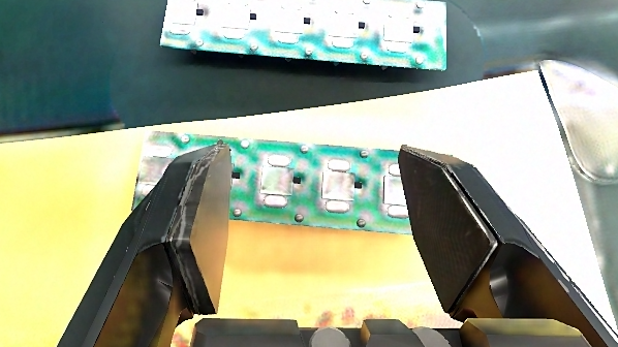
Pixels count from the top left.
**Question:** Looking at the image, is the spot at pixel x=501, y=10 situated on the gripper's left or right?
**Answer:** right

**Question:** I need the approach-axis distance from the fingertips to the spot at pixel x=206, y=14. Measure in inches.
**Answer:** approximately 3.9 in

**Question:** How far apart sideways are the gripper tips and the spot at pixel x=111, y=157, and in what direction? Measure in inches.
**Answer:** left 4.4 in

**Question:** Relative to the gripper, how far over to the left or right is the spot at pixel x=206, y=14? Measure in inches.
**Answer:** left 2.1 in

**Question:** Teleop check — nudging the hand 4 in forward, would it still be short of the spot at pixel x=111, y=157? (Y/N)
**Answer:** N

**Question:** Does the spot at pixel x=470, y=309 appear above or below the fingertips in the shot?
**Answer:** below

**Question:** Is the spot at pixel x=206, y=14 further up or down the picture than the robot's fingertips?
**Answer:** up

